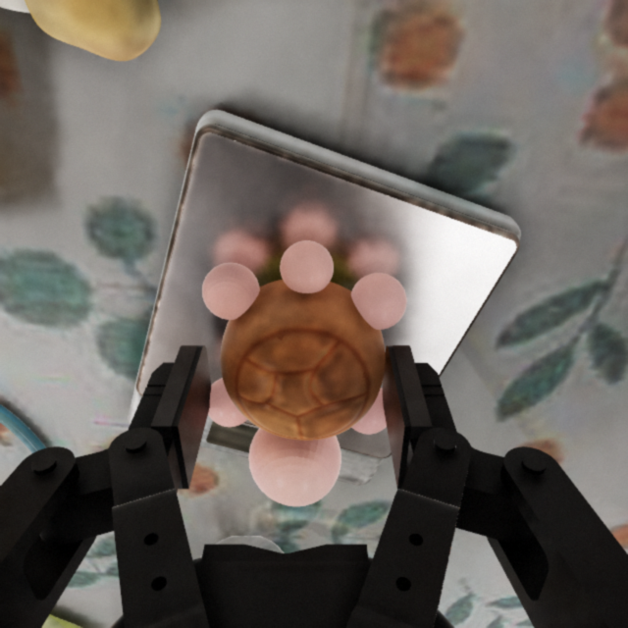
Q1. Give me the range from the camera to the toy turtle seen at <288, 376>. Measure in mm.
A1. 144

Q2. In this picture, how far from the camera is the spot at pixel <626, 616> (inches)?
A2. 3.5

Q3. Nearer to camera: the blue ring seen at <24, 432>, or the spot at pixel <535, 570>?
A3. spot at pixel <535, 570>

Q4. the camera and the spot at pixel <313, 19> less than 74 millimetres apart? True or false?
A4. false

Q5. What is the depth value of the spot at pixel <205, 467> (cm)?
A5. 23.3

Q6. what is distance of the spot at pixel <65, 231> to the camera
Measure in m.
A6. 0.174

